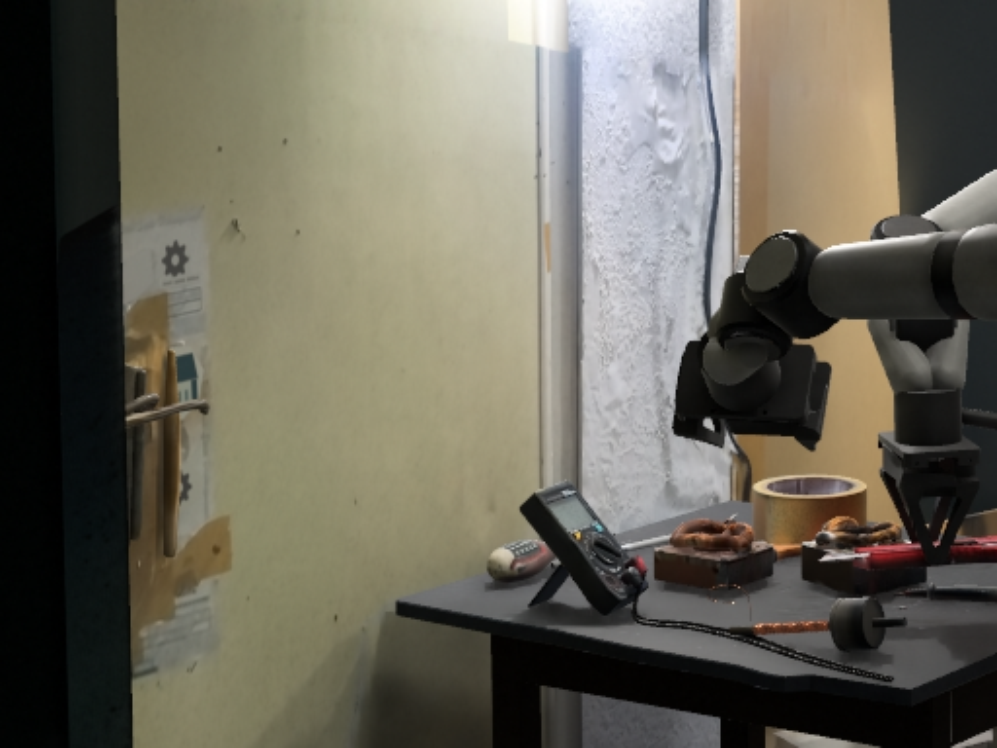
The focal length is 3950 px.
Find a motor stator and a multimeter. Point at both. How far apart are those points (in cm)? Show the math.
Motor stator: pixel (717, 542), depth ≈ 344.9 cm
Multimeter: pixel (583, 544), depth ≈ 336.9 cm
Gap in the image plane ≈ 11.9 cm
Depth gap = 344.9 - 336.9 = 8.0 cm
Distance = √(gap in the image plane² + depth gap²) = √(11.9² + 8.0²) = 14.3 cm
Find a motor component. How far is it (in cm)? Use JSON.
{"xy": [857, 622], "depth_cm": 321.8}
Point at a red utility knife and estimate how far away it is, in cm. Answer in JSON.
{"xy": [861, 560], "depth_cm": 331.9}
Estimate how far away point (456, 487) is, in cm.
352.6
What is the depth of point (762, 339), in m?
2.916
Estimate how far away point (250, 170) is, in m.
3.261
